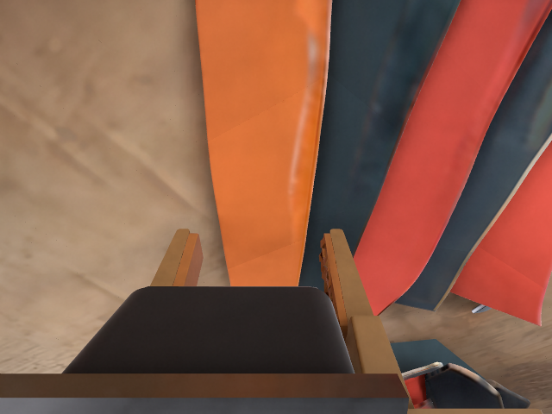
**Question:** Depth reading at point (x=448, y=11)?
**Answer:** Approximately 3.0 in.

**Question:** Depth reading at point (x=31, y=273)?
**Answer:** Approximately 5.4 in.

**Question:** Depth reading at point (x=245, y=5)?
**Answer:** Approximately 3.1 in.

**Question:** Depth reading at point (x=341, y=47)?
**Answer:** Approximately 3.3 in.

